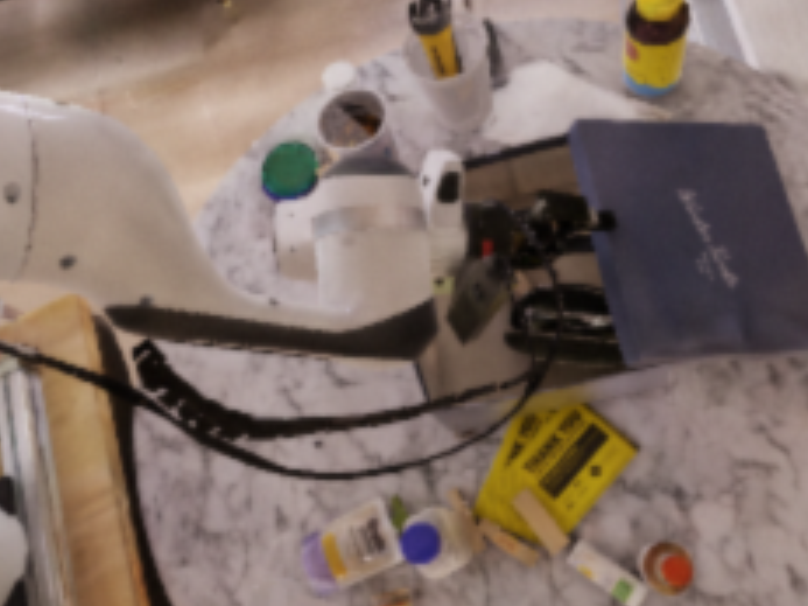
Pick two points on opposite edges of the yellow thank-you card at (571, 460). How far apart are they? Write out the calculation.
Actual size: about 12.3 cm
Edges: (538, 498), (608, 421)
Apparent size = sqrt((608 - 538)^2 + (498 - 421)^2) = 104 px
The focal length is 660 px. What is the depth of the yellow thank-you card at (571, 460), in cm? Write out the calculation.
Distance = focal length * actual size / apparent size = 660 * 12.3 / 104 = 78.1 cm
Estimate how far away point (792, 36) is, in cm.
111.9
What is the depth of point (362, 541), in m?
0.78
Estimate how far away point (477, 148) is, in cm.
97.2
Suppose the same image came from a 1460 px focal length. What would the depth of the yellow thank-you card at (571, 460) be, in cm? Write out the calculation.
Distance = focal length * actual size / apparent size = 1460 * 12.3 / 104 = 172.7 cm
